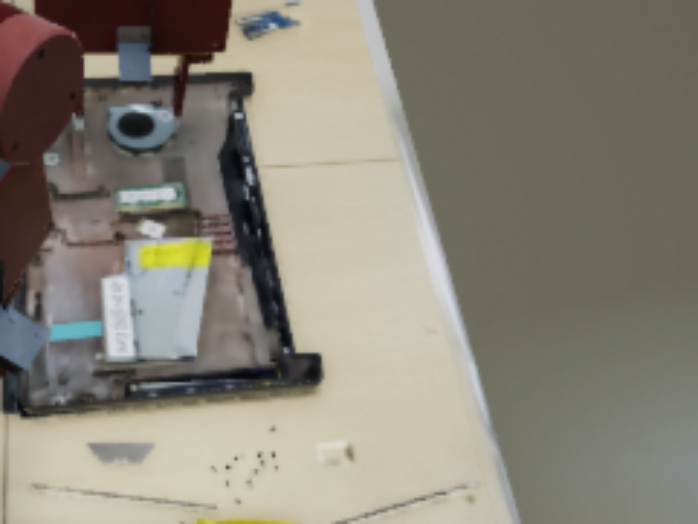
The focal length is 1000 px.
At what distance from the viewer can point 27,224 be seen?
0.55 m

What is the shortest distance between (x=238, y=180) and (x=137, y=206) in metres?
0.10

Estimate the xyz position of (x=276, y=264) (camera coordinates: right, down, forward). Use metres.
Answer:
(-0.071, 0.002, 0.926)

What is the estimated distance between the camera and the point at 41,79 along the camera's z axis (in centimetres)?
34.8

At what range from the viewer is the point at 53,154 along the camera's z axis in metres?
0.96

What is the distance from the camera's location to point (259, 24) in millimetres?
1120

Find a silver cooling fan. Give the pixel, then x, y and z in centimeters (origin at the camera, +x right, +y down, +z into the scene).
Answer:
(131, 120), at (-22.3, -14.4, 99.3)

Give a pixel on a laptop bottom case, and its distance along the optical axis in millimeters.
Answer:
[204, 140], 1000 millimeters

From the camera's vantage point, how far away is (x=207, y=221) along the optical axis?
94.0cm

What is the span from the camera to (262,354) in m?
0.86

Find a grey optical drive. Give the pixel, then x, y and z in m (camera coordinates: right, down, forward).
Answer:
(140, 302), at (-0.186, 0.035, 0.864)

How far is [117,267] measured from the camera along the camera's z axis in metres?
0.89

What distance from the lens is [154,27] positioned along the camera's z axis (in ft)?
2.69

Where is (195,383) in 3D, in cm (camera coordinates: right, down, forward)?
(-13.1, 10.1, 82.7)

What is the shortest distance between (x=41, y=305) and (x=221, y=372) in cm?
17.0
